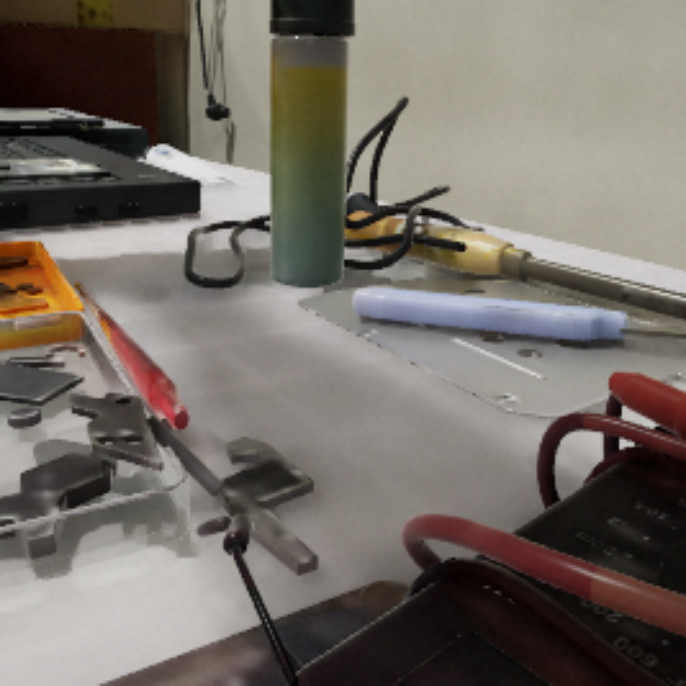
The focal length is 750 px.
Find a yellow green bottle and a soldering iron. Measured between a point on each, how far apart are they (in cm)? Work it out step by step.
Yellow green bottle: pixel (294, 235), depth ≈ 31.5 cm
Soldering iron: pixel (587, 281), depth ≈ 29.8 cm
Offset across the image ≈ 11.9 cm
Depth offset = 31.5 - 29.8 = 1.7 cm
Straight-line distance = √(offset across the image² + depth offset²) = √(11.9² + 1.7²) = 12.0 cm
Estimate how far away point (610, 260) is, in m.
0.38
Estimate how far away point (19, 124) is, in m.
0.72
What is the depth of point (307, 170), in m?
0.31
